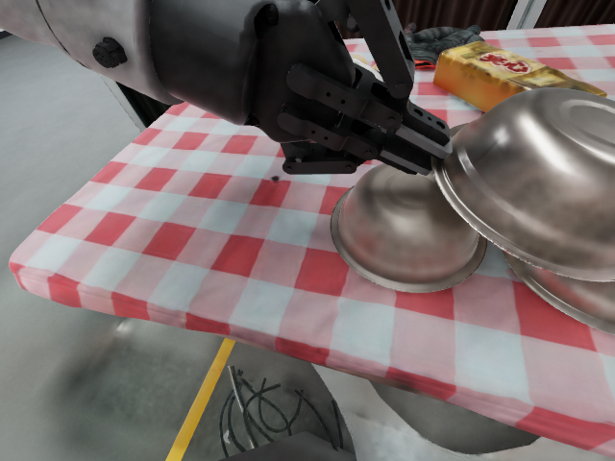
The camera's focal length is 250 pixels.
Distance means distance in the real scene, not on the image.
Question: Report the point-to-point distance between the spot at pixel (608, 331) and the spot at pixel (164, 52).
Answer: It's about 30.7 cm.

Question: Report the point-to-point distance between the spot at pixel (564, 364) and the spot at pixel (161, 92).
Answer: It's about 29.6 cm.

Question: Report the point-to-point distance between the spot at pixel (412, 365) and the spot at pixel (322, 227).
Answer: It's about 13.1 cm.

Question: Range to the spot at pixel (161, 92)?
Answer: About 15.1 cm.

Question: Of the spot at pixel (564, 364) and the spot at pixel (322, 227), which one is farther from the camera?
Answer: Looks like the spot at pixel (322, 227).

